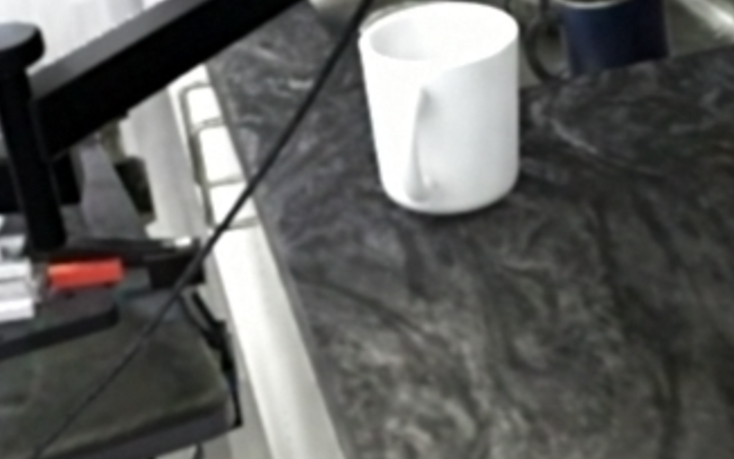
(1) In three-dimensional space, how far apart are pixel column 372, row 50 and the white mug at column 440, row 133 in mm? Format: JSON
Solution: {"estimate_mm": 65}
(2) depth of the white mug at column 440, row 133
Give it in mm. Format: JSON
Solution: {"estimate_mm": 683}
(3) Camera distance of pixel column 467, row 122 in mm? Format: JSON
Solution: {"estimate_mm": 681}
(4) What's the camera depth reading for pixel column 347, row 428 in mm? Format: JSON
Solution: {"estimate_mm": 573}
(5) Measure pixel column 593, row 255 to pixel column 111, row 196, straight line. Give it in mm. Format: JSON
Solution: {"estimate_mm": 420}
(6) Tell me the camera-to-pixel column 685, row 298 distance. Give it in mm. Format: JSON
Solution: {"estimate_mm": 629}
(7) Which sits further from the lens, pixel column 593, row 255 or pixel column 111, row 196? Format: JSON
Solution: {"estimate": "pixel column 111, row 196"}
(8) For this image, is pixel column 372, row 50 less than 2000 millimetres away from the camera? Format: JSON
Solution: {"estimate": true}
